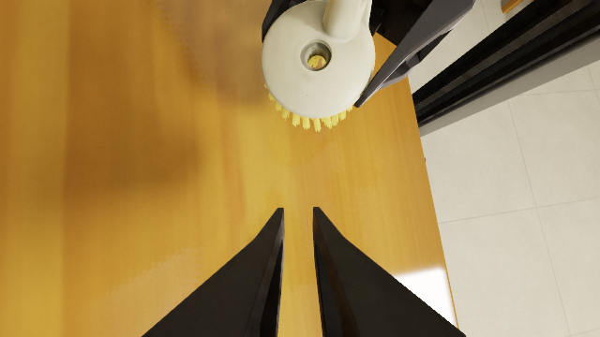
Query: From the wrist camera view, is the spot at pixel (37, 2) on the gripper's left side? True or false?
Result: true
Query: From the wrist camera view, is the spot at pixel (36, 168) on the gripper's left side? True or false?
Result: true
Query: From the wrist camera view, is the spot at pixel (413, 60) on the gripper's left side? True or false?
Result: false
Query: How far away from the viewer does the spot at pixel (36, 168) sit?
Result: 8 inches
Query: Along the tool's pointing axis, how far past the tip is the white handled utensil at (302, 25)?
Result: 2 inches
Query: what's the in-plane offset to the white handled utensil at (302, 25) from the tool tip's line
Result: right by 0 inches, then up by 3 inches
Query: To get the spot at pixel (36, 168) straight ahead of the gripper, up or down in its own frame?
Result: down
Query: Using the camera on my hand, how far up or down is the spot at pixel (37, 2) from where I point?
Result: up by 4 inches
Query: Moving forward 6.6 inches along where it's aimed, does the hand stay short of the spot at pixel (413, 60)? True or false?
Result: false
